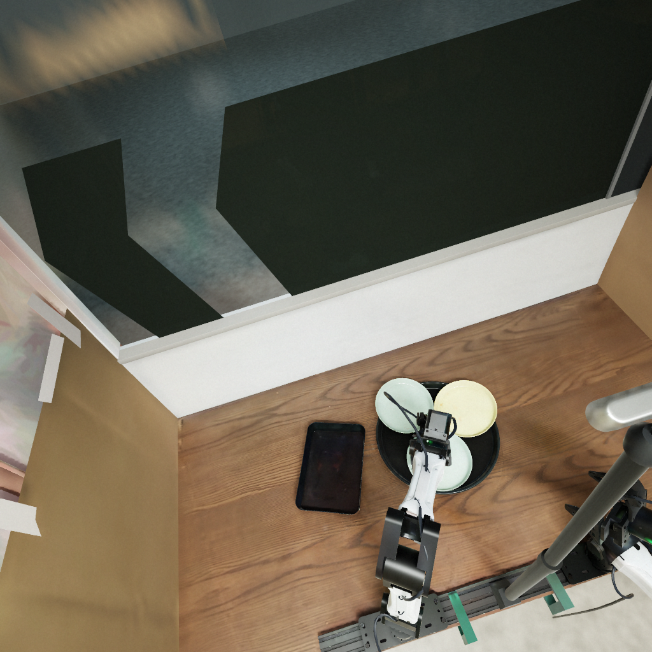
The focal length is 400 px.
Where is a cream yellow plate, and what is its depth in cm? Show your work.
Position in the image: (463, 401)
Edge pixels: (448, 384), (487, 430)
Apparent size = sqrt((487 - 448)**2 + (430 - 384)**2) = 60 px
Physical size ~ 17.9 cm
Distance = focal length * physical size / apparent size = 400 * 17.9 / 60 = 119.3 cm
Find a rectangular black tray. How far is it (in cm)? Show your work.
Position in the image: (337, 460)
Edge pixels: (327, 512), (334, 422)
Apparent size = sqrt((334 - 327)**2 + (512 - 422)**2) = 90 px
Physical size ~ 26.2 cm
Distance = focal length * physical size / apparent size = 400 * 26.2 / 90 = 116.4 cm
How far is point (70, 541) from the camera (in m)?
0.782
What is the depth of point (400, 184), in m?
1.024
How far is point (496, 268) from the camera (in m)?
1.294
